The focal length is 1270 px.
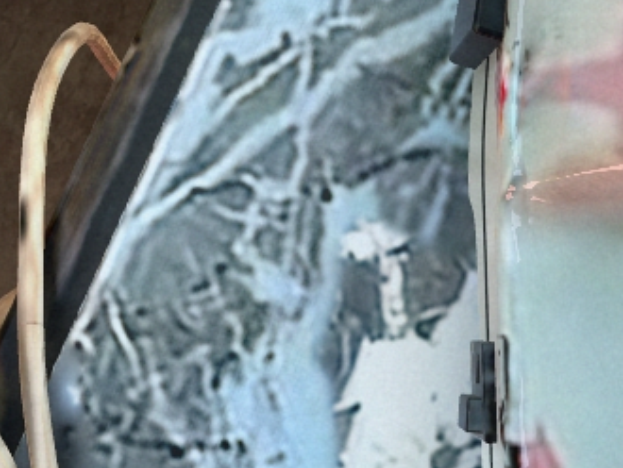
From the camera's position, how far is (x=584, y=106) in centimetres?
18.7

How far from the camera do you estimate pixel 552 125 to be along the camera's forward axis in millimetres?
192

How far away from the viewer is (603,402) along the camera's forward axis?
19.7 centimetres

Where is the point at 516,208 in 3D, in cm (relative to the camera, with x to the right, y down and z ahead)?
(3.3, -0.4, 20.1)

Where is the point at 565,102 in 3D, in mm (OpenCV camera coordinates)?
(38, -20, 190)

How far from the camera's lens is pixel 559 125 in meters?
0.19

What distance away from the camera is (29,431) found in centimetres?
25.5

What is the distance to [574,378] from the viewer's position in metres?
0.20

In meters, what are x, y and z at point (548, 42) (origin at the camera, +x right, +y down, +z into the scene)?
(0.036, -0.029, 0.194)

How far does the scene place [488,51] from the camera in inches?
8.39

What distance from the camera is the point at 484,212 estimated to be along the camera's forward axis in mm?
215

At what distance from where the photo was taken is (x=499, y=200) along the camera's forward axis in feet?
0.67
